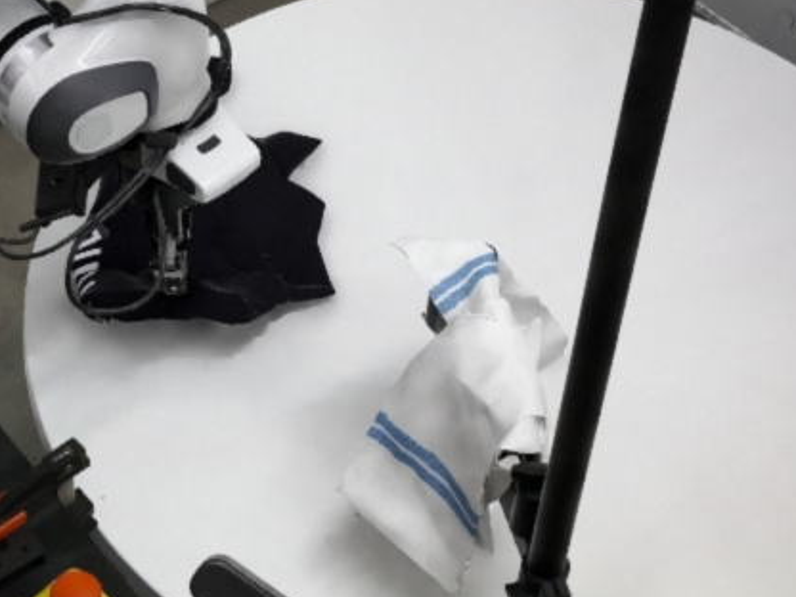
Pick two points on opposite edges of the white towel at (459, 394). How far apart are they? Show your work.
Actual size ≈ 25.6 cm
Endpoints: (423, 568), (490, 248)
Apparent size = sqrt((490 - 423)^2 + (568 - 248)^2) = 327 px
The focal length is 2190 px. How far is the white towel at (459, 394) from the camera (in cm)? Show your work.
Depth = focal length * actual size / apparent size = 2190 * 25.6 / 327 = 171.4 cm
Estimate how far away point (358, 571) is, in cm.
182.6
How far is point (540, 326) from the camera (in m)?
1.718
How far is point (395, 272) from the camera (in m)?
2.039
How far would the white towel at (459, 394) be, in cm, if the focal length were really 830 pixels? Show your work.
Depth = focal length * actual size / apparent size = 830 * 25.6 / 327 = 65.0 cm
